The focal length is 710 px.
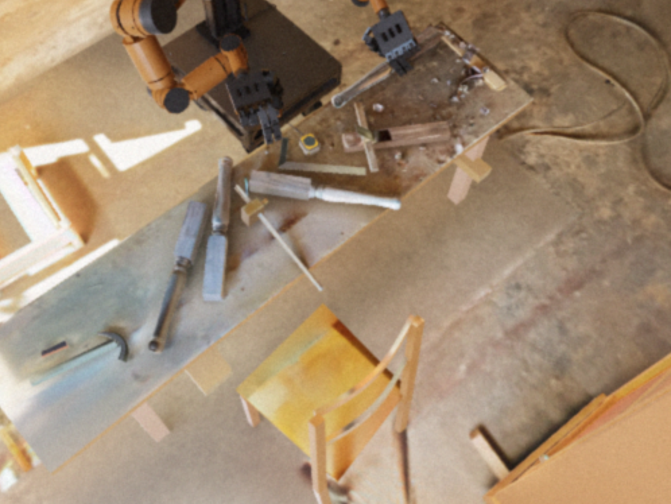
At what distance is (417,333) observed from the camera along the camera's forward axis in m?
2.076

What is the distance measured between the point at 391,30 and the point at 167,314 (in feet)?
4.200

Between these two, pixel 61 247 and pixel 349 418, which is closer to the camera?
pixel 349 418

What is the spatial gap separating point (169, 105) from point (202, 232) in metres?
0.450

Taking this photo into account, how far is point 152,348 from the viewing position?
6.959ft

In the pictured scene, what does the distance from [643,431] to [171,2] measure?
5.773ft

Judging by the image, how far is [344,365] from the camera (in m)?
2.418

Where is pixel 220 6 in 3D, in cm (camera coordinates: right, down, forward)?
(-48.4, -103.1, 292.7)

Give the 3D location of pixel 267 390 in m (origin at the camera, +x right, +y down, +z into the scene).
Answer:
(-0.227, 0.459, 2.372)

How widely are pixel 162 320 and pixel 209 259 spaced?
0.240m

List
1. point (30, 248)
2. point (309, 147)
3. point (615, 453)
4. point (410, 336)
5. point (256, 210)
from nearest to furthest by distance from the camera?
1. point (615, 453)
2. point (410, 336)
3. point (256, 210)
4. point (309, 147)
5. point (30, 248)

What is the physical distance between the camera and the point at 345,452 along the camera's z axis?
2.292 m

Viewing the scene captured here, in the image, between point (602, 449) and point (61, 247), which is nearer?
point (602, 449)

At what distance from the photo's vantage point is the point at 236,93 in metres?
2.277

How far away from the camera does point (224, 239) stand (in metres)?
2.277

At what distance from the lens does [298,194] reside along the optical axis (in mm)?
2384

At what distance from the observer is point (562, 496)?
2054mm
